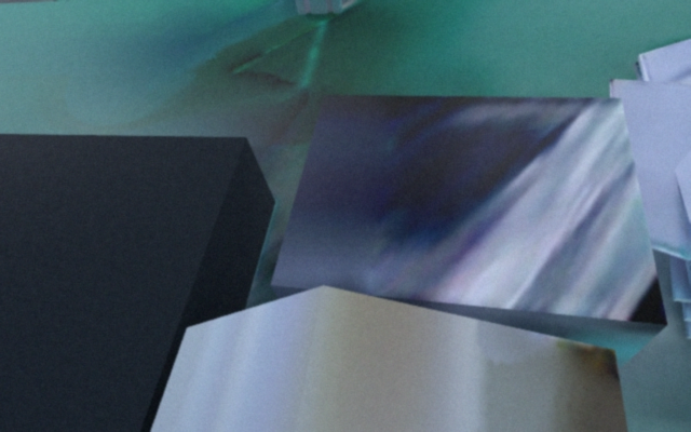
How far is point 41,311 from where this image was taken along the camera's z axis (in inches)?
12.68

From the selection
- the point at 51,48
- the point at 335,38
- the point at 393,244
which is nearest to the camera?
the point at 393,244

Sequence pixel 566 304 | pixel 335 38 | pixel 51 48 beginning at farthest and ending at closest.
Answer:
pixel 51 48, pixel 335 38, pixel 566 304

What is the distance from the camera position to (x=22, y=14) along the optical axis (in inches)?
29.44

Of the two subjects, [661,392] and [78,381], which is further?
[661,392]

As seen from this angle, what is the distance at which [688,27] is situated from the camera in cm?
52.0

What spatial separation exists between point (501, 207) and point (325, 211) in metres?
0.106

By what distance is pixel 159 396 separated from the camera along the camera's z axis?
0.284 meters

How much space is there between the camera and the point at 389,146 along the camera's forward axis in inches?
12.63

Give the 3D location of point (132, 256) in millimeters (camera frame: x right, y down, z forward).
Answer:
(-151, 29, 337)

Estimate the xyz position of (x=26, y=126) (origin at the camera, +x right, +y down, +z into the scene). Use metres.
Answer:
(-0.393, -0.110, 0.585)

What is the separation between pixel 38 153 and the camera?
41.5 cm

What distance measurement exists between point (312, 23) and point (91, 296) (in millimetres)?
449

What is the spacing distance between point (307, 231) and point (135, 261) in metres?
0.133

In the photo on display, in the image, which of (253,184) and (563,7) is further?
(563,7)

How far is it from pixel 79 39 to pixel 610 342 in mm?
748

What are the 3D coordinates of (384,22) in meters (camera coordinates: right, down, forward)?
(0.050, -0.246, 0.603)

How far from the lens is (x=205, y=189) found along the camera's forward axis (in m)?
0.363

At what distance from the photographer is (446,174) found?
0.986ft

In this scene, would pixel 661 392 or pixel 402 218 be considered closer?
pixel 402 218

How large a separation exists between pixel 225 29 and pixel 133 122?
186mm

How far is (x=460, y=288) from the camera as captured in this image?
25.6 cm

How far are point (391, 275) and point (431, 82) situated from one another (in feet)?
1.071
